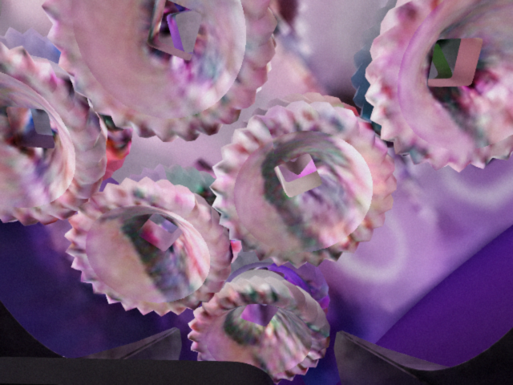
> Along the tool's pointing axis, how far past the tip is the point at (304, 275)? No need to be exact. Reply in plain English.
The fingertips would draw level with the point at (304, 275) after a forward move of 0.02 metres.
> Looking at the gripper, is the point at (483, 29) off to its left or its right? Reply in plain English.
From the hand's current position, the point at (483, 29) is to the right.
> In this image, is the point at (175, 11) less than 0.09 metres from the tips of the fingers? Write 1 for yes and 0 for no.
0
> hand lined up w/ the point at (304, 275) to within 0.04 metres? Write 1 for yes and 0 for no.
1
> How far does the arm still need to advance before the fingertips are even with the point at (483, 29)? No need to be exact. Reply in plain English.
The fingertips would draw level with the point at (483, 29) after a forward move of 0.01 metres.
